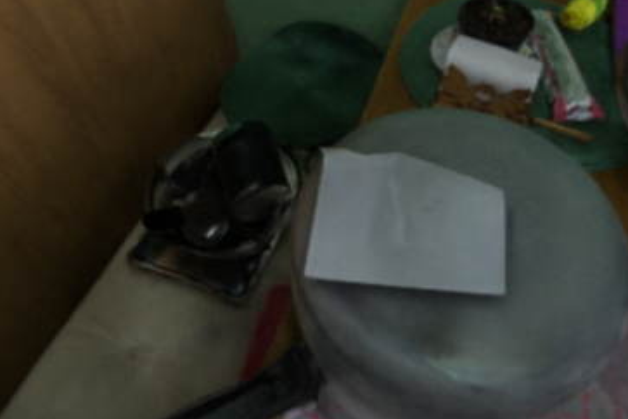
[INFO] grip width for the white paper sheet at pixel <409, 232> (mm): 77
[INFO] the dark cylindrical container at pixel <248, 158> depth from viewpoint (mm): 689
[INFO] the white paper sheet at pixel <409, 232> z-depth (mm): 266
